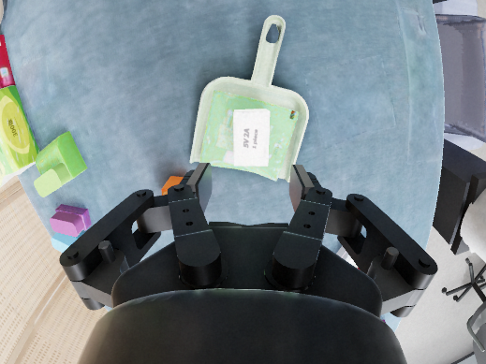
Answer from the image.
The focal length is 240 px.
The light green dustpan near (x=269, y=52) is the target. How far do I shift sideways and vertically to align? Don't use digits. seventeen millimetres right, then ninety-one millimetres up
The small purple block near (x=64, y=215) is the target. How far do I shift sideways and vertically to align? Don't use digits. two hundred ninety-eight millimetres left, then one hundred four millimetres down
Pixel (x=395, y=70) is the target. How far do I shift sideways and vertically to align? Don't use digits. one hundred seventy-five millimetres right, then ninety-two millimetres up
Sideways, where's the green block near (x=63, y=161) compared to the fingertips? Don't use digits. two hundred forty-nine millimetres left
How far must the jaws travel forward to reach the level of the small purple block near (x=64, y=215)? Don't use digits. one hundred nine millimetres
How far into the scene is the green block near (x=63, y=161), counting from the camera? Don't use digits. two hundred fifty millimetres
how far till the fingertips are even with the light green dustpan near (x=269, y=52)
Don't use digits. one hundred twelve millimetres
